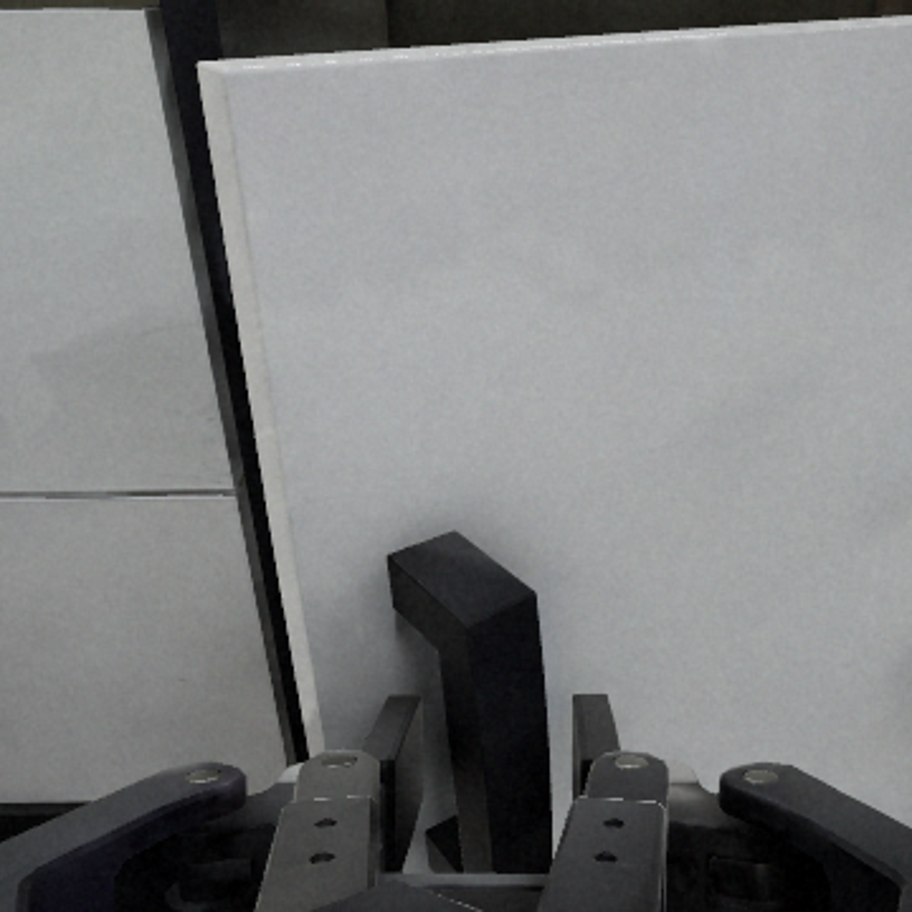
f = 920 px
the point at x=796, y=685 offset left or right of the fingertips = right: 8 cm
the point at x=796, y=685 camera range = 27 cm
